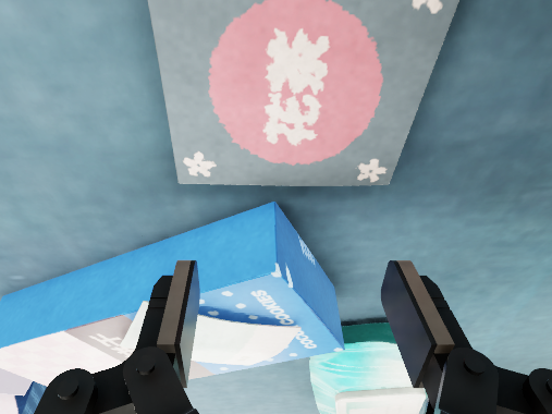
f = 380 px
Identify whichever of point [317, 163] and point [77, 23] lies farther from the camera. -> point [317, 163]
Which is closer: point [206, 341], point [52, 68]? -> point [52, 68]
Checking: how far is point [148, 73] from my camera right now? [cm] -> 14.6 cm
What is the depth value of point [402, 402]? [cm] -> 32.0 cm
